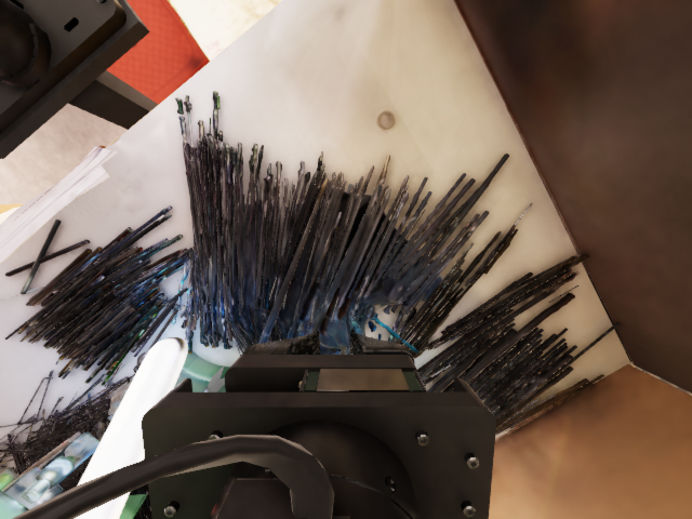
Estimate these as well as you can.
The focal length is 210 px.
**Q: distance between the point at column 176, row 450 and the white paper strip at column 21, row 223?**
~39.5cm

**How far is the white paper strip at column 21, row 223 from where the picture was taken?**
~22.8cm

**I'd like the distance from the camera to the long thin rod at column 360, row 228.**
~22.1cm

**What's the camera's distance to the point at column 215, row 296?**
~24.5cm

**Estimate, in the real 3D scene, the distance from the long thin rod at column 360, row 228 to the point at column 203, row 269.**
~18.0cm

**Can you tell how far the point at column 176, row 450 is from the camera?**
~2.2cm

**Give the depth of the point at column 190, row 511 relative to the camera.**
~6.4cm

